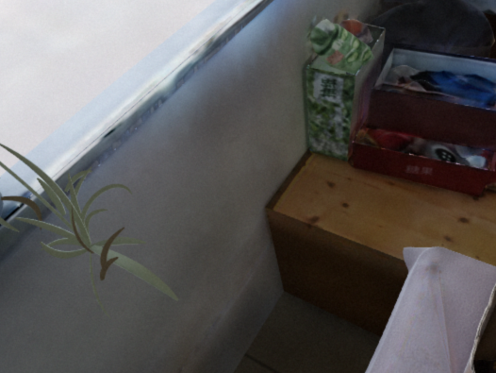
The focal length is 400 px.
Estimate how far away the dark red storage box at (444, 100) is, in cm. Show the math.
Physical span ≈ 31.6 cm
Edge pixels: (425, 184), (456, 53)
Apparent span = √((456 − 425)² + (184 − 53)²) = 135 px
Distance = focal length × physical span / apparent span = 400 × 31.6 / 135 = 93.6 cm
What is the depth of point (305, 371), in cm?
117.7
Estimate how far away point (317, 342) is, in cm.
122.4
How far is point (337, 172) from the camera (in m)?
1.02
